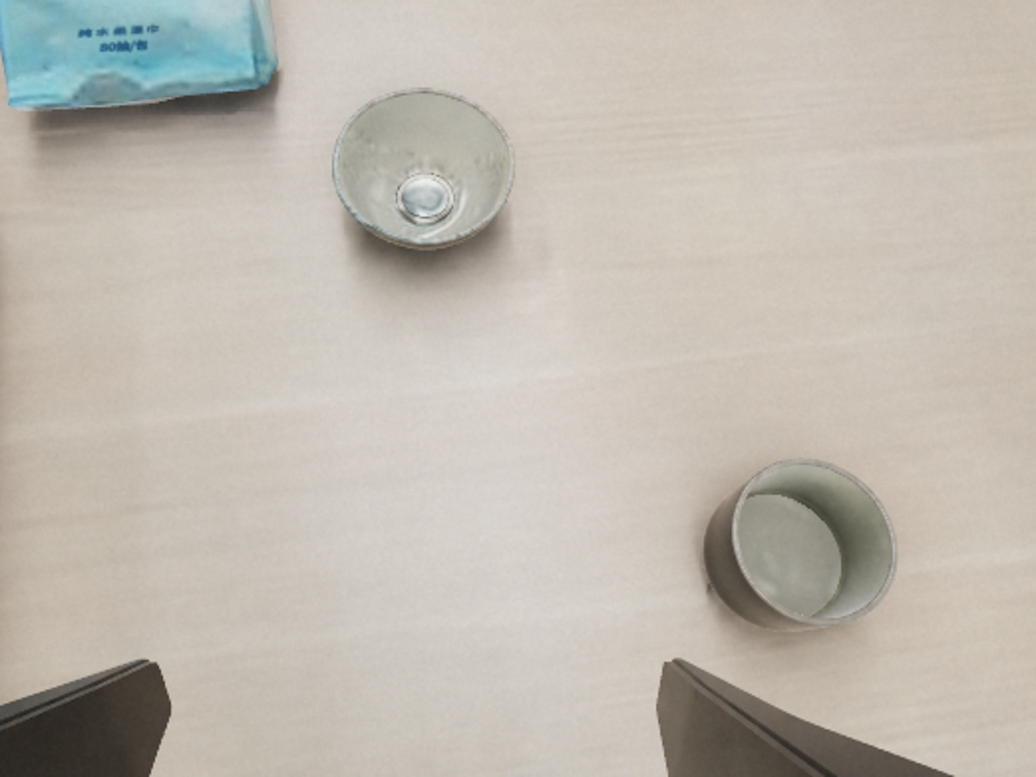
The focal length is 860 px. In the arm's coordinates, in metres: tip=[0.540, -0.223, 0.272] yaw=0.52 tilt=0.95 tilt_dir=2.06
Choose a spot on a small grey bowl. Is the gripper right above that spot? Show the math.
Small grey bowl: pixel (428, 191)
Spot straight below the gripper: (429, 691)
Error right in the image ≈ -0.006 m
Error up in the image ≈ 0.201 m
Image right, in the arm's axes = (cos(yaw), sin(yaw)) = (cos(0.52), sin(0.52)) = (0.868, 0.497)
Image up, in the arm's axes = (-sin(yaw), cos(yaw)) = (-0.497, 0.868)
Move = error right × image right + error up × image up = -0.006 × (0.868, 0.497) + 0.201 × (-0.497, 0.868) = (-0.105, 0.171) m
New position = tip + move = (0.540, -0.223) + (-0.105, 0.171) = (0.435, -0.052) m
Length of the move = √((-0.105)² + 0.171²) = 0.201 m
Lined up (within 0.02 m)? 0.201 ≥ 0.02, so no
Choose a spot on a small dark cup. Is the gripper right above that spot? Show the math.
Small dark cup: pixel (780, 547)
Spot straight below the gripper: (429, 691)
Error right in the image ≈ 0.130 m
Error up in the image ≈ 0.051 m
Image right, in the arm's axes = (cos(yaw), sin(yaw)) = (cos(0.52), sin(0.52)) = (0.868, 0.497)
Image up, in the arm's axes = (-sin(yaw), cos(yaw)) = (-0.497, 0.868)
Move = error right × image right + error up × image up = 0.130 × (0.868, 0.497) + 0.051 × (-0.497, 0.868) = (0.087, 0.109) m
New position = tip + move = (0.540, -0.223) + (0.087, 0.109) = (0.627, -0.114) m
Length of the move = √(0.087² + 0.109²) = 0.139 m
Lined up (within 0.02 m)? 0.139 ≥ 0.02, so no
